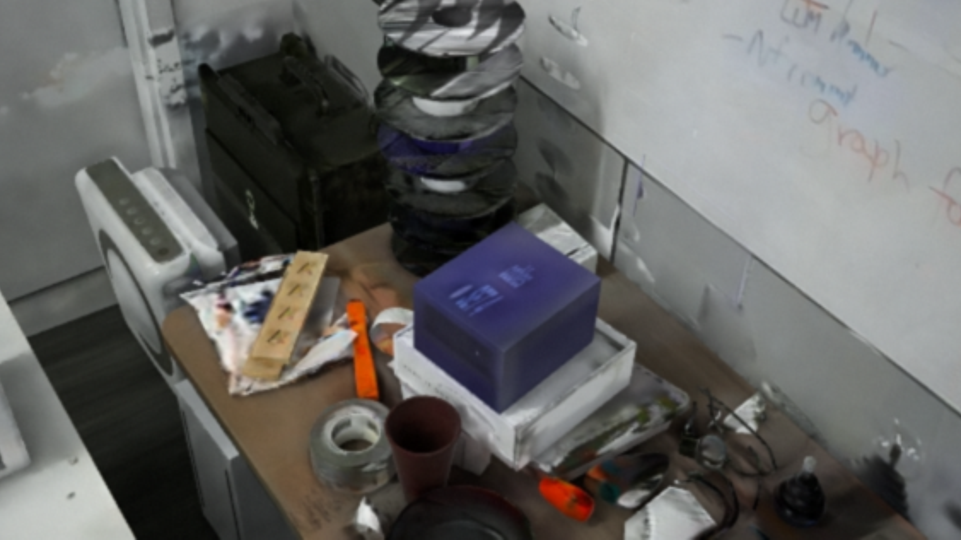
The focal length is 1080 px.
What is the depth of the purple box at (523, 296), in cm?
131.2
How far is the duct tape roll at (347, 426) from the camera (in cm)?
141.3
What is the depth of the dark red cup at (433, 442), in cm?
125.0
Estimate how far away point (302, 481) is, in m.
1.354
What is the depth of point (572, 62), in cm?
161.3
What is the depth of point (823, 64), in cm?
121.9
